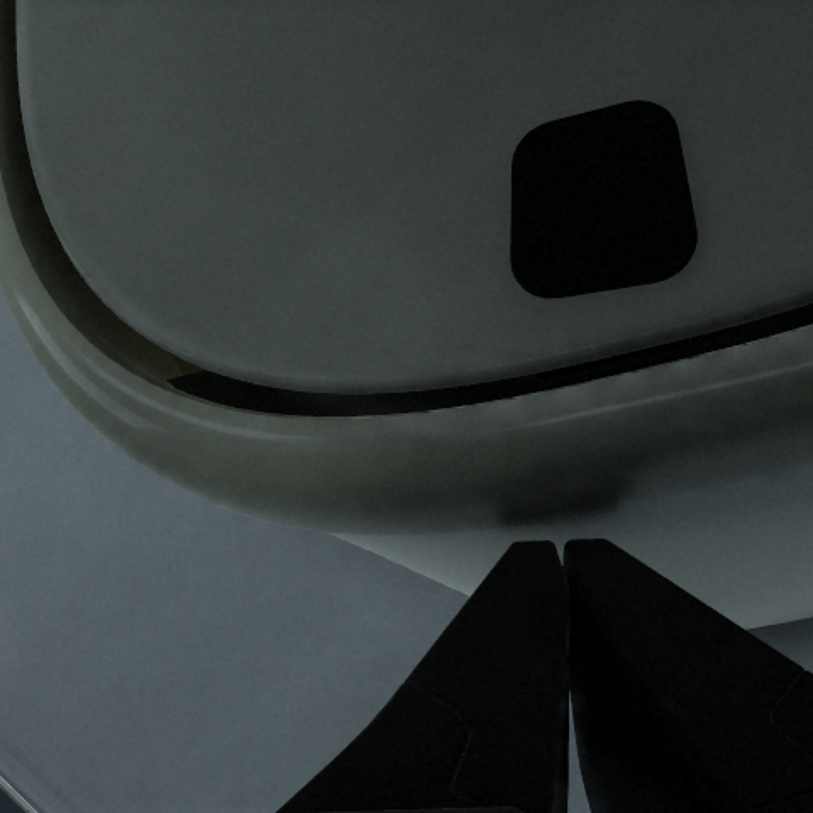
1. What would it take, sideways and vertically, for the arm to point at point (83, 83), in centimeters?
Depth aside, aligning with point (83, 83) needs a move of 4.7 cm left and 4.6 cm up.
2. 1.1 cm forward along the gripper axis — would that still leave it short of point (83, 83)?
Yes
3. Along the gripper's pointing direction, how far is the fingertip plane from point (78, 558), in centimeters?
The forward distance from the fingertips along the tool axis to point (78, 558) is 13.3 cm.
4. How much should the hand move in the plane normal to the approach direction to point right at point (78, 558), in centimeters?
The sideways and vertical offset from the gripper's axis to point (78, 558) is 9.2 cm left and 6.7 cm down.
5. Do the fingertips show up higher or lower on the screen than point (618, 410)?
In the image, the fingertips appear lower than point (618, 410).
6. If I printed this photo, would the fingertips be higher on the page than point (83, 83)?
No.
